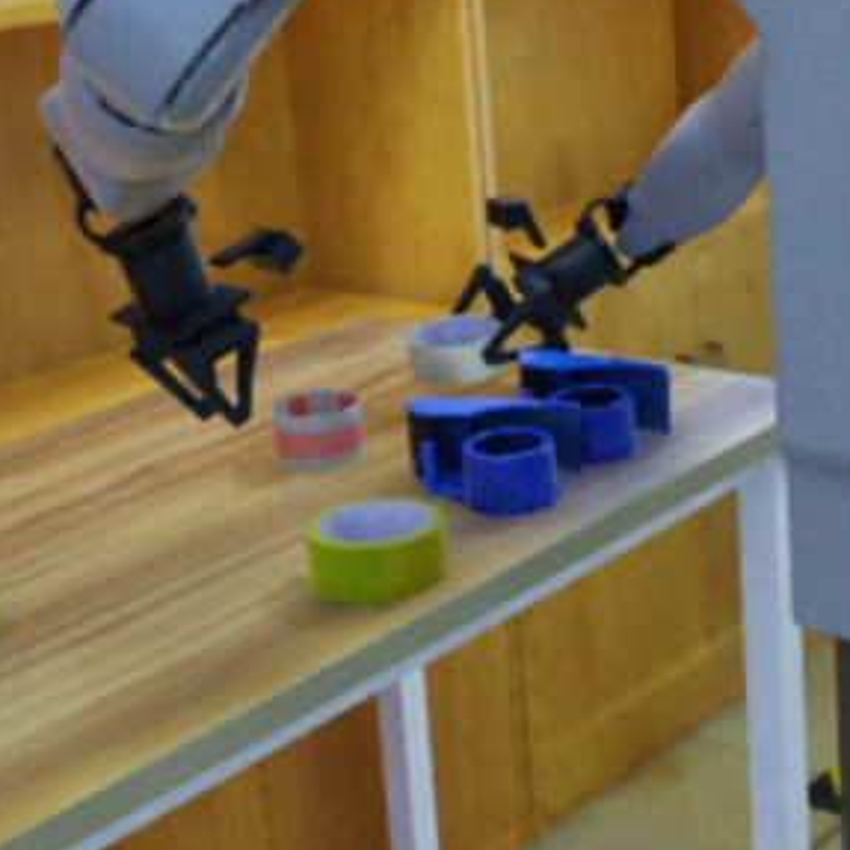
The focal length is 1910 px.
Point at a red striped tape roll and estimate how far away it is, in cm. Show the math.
Position in the image: (330, 422)
Opposite edges: (272, 434), (361, 425)
Span in pixels = √((361 − 272)² + (434 − 425)²) = 89 px
Actual span ≈ 7.7 cm
Distance = focal length × actual span ÷ span in pixels = 1910 × 7.7 ÷ 89 = 165.2 cm
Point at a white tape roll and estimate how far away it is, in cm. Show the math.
Position in the image: (445, 356)
Opposite edges: (408, 357), (485, 346)
Span in pixels = √((485 − 408)² + (357 − 346)²) = 78 px
Actual span ≈ 7.3 cm
Distance = focal length × actual span ÷ span in pixels = 1910 × 7.3 ÷ 78 = 178.8 cm
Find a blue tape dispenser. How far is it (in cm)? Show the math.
Position in the image: (519, 460)
Opposite edges: (412, 456), (579, 456)
Span in pixels = 579 − 412 = 167 px
Actual span ≈ 13.8 cm
Distance = focal length × actual span ÷ span in pixels = 1910 × 13.8 ÷ 167 = 157.8 cm
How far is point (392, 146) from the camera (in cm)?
231.7
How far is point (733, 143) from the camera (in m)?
1.69
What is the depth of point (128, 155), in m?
1.09
